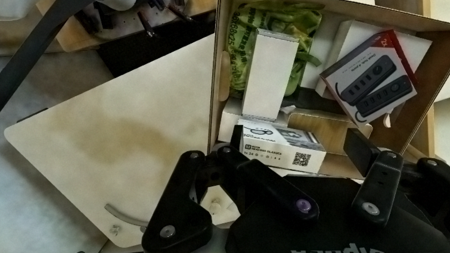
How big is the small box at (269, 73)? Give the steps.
True size ~ 17.4 cm
Edge pixels: (260, 118), (278, 32)
Size in the image = sqrt((278 - 260)**2 + (118 - 32)**2) = 88 px
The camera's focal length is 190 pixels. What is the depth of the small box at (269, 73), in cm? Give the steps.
Distance from the camera = focal length * true size / size in the image = 190 * 17.4 / 88 = 37.6 cm
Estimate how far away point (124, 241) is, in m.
0.94
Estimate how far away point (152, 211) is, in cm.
84.6
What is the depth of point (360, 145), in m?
0.13
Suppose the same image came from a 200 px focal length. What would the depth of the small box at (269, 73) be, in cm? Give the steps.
Distance from the camera = focal length * true size / size in the image = 200 * 17.4 / 88 = 39.5 cm
